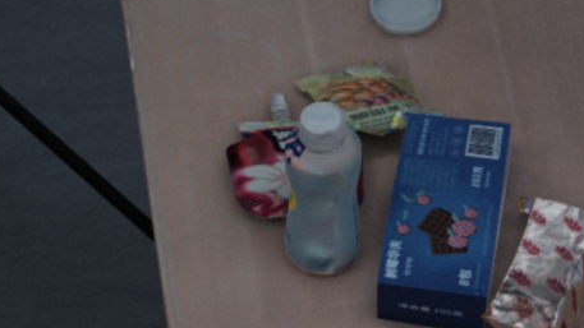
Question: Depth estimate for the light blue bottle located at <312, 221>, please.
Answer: The z-distance from the camera to the light blue bottle located at <312, 221> is 2.65 m.

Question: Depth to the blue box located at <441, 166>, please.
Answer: In this image, the depth of the blue box located at <441, 166> is roughly 2.72 m.

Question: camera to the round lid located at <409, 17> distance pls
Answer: Relative to the camera, the round lid located at <409, 17> sits at a depth of 2.92 m.

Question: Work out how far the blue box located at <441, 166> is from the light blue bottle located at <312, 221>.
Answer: Measured in 3D, the distance from the blue box located at <441, 166> to the light blue bottle located at <312, 221> is 0.14 m.

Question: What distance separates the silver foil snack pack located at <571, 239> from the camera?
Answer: From the look of it, the silver foil snack pack located at <571, 239> is 2.68 m from the camera.

